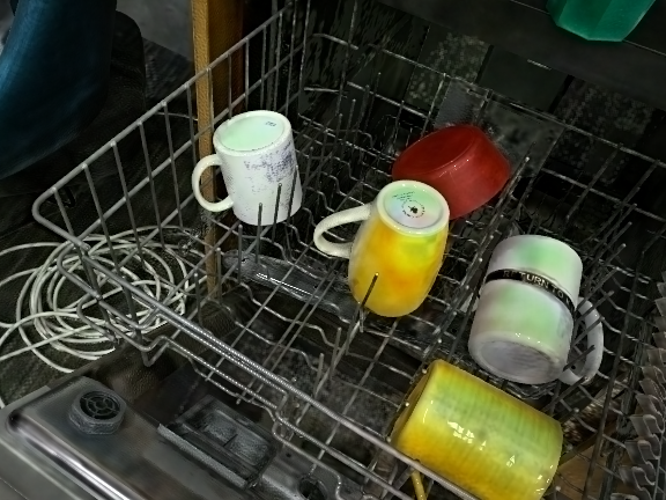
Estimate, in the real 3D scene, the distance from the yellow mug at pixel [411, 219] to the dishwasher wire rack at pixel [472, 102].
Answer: 24.4 centimeters or so.
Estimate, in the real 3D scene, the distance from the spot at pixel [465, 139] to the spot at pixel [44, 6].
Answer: 53.6 centimeters or so.
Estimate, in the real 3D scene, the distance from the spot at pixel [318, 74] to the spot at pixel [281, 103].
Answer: 9.5 centimeters or so.
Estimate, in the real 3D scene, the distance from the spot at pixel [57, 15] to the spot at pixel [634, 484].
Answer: 77.1 centimeters or so.
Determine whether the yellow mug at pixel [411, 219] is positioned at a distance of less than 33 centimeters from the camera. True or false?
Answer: false
